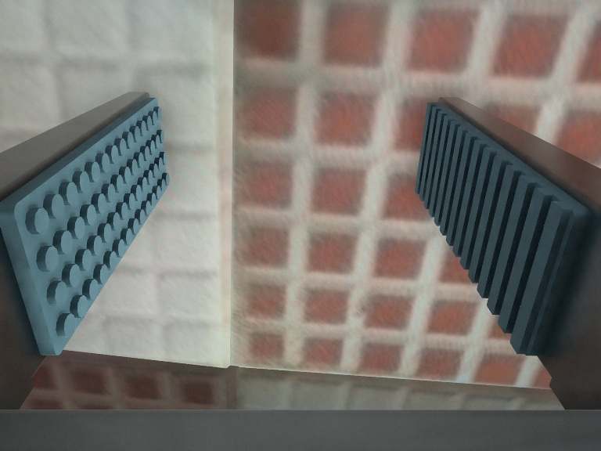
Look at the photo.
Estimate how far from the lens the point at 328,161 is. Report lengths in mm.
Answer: ~129mm
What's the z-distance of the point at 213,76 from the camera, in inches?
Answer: ~4.7in
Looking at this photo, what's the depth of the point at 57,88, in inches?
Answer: ~4.8in
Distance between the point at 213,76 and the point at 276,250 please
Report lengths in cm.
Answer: ~5.6cm
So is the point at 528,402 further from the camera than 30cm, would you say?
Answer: nope
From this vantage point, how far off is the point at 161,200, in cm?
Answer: ~13.8cm
